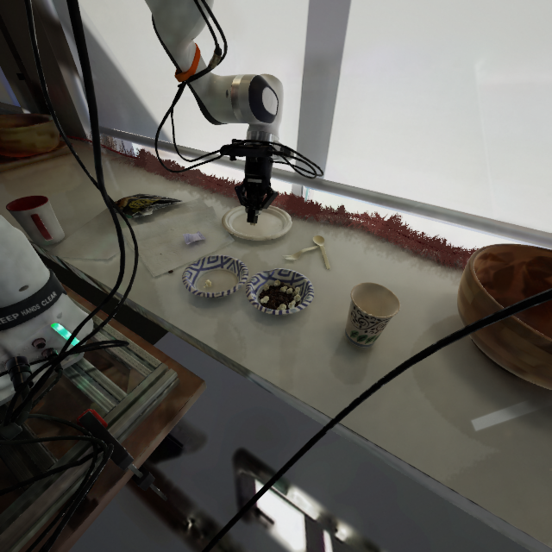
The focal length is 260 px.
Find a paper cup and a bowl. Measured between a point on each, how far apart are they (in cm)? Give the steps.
Paper cup: at (361, 321), depth ≈ 45.4 cm
Bowl: at (252, 292), depth ≈ 57.8 cm
Gap across the image ≈ 20.5 cm
Depth gap = 57.8 - 45.4 = 12.4 cm
Total distance = √(gap across the image² + depth gap²) = √(20.5² + 12.4²) = 24.0 cm
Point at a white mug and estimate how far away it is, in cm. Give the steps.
Location: (39, 228)
Edges: (24, 197), (47, 244)
Apparent size = √((47 - 24)² + (244 - 197)²) = 52 px
Actual size ≈ 13.5 cm
Depth = focal length × actual size / apparent size = 260 × 13.5 / 52 = 67.5 cm
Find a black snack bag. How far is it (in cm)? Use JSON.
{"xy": [133, 202], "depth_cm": 86.6}
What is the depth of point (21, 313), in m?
0.415
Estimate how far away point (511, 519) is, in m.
0.330
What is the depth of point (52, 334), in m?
0.456
